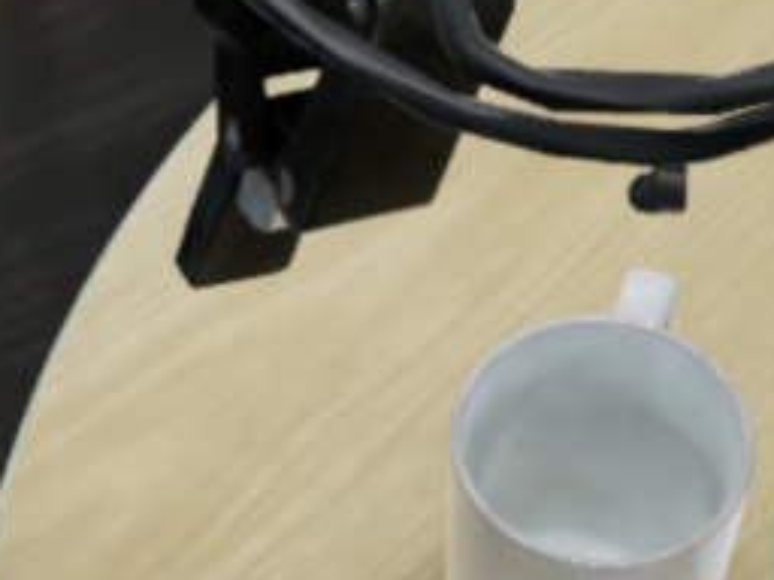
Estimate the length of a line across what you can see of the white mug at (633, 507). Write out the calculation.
Physical size ≈ 8.7 cm
Endpoints: (447, 504), (743, 510)
Apparent size = √((743 − 447)² + (510 − 504)²) = 296 px
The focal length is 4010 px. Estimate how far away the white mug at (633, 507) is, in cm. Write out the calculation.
Depth = focal length × physical size / apparent size = 4010 × 8.7 / 296 = 117.9 cm
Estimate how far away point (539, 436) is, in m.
1.244
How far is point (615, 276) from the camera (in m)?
1.365
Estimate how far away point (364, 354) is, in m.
1.344
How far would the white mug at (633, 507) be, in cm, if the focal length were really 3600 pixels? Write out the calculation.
Depth = focal length × physical size / apparent size = 3600 × 8.7 / 296 = 105.8 cm
